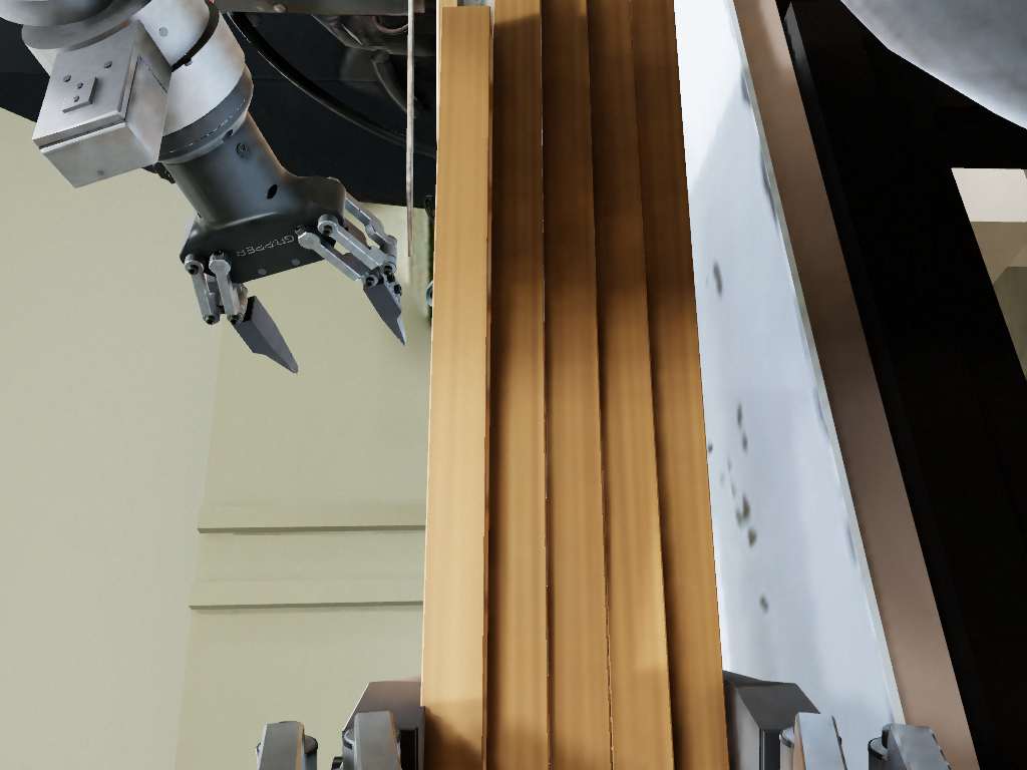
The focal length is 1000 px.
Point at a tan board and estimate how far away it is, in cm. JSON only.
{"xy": [516, 608], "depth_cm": 18.9}
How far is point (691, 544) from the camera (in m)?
0.20
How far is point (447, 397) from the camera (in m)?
0.20
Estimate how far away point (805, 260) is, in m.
0.28
